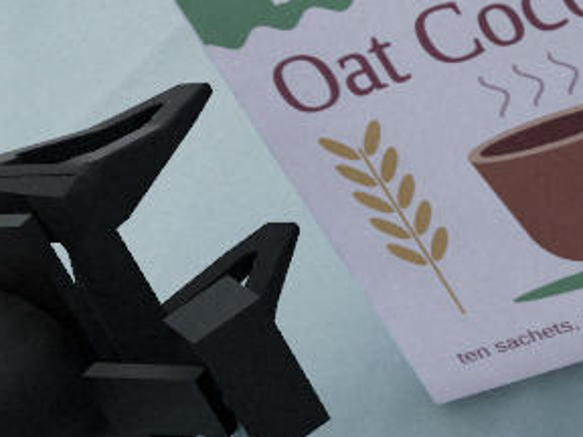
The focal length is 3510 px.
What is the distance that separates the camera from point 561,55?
1005mm

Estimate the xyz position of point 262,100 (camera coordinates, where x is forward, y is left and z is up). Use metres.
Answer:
(1.029, 0.009, 0.035)

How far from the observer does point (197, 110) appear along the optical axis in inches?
41.22

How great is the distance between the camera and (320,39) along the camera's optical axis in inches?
39.84

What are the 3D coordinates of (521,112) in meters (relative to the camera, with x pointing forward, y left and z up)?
(1.020, -0.067, 0.031)

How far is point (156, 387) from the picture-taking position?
37.58 inches

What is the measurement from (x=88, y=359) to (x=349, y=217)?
0.103 m

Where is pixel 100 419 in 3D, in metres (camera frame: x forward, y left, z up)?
(1.002, 0.055, -0.057)

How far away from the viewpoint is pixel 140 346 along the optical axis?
1.005 m

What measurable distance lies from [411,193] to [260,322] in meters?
0.120

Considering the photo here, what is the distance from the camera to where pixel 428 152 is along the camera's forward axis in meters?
1.034

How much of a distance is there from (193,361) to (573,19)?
0.150m

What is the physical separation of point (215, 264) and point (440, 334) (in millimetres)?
72

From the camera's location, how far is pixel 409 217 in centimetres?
105.1

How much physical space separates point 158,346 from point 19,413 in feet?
0.168

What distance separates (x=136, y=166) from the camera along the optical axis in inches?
39.78

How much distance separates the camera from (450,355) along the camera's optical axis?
108.4cm

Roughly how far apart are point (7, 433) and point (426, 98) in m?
0.158
